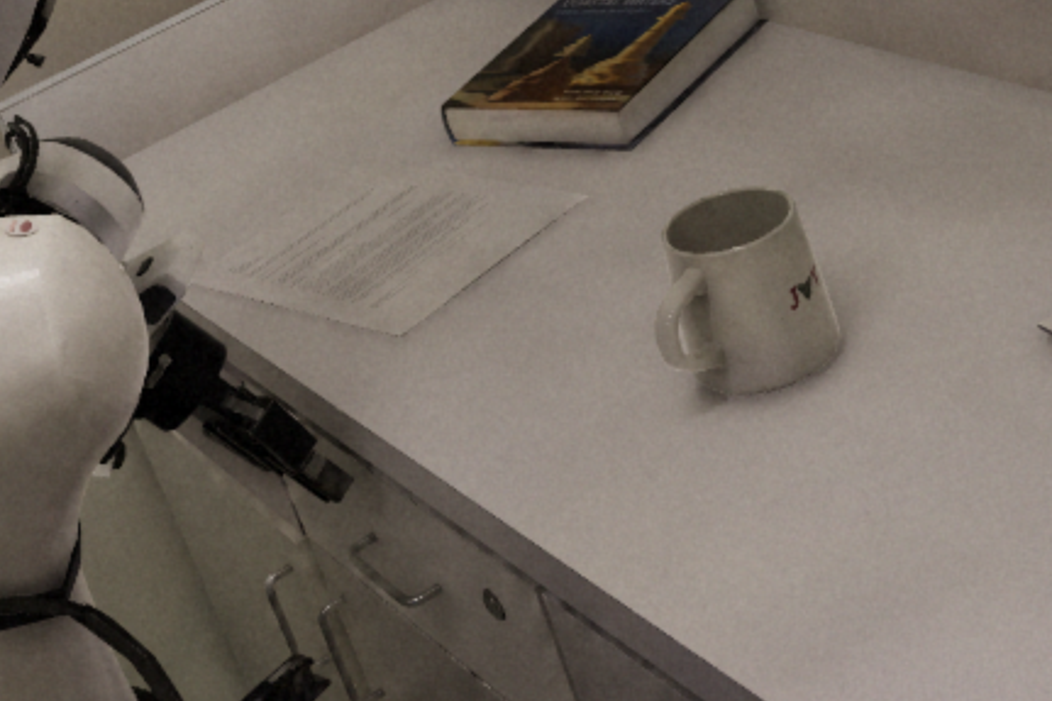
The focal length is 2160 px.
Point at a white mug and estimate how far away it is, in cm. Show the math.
Position in the image: (740, 235)
Edges: (701, 198), (766, 391)
Size in pixels = √((766 - 701)² + (391 - 198)²) = 204 px
Actual size ≈ 13.6 cm
Distance from the camera = focal length × actual size / size in pixels = 2160 × 13.6 / 204 = 144.0 cm
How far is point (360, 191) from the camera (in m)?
1.879
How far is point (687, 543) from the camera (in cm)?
127.9
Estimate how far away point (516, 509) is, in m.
1.368
